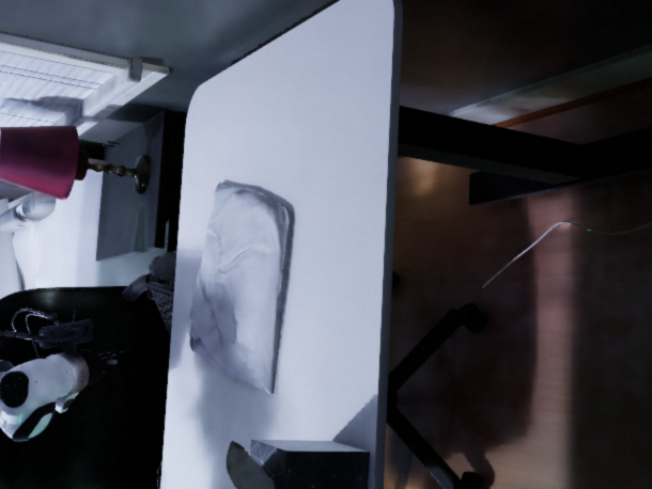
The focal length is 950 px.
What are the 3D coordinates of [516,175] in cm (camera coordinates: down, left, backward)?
(-14.1, -39.1, -195.0)

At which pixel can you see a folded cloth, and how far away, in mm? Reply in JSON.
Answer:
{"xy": [257, 278], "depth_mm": 1549}

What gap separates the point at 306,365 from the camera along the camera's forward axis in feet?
4.648

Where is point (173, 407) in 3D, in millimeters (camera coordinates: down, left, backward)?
(326, 304, -1876)

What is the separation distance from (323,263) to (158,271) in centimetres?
90.4

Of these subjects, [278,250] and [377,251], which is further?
[278,250]

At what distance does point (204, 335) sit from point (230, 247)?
6.96 inches

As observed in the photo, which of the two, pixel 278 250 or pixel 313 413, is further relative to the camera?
pixel 278 250

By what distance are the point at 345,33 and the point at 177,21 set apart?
43.9cm

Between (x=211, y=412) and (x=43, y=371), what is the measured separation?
0.367 meters

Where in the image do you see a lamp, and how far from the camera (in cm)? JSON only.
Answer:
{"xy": [34, 168], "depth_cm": 223.5}

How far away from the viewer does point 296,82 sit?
1.552 m

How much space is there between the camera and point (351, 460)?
4.011ft

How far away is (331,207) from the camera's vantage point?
4.600 ft

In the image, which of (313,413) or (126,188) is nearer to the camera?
(313,413)

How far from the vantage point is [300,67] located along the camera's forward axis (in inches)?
60.81

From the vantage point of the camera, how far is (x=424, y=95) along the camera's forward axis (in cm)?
211.5

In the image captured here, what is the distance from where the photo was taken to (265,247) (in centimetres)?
154.0

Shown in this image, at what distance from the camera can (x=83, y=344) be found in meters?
2.302
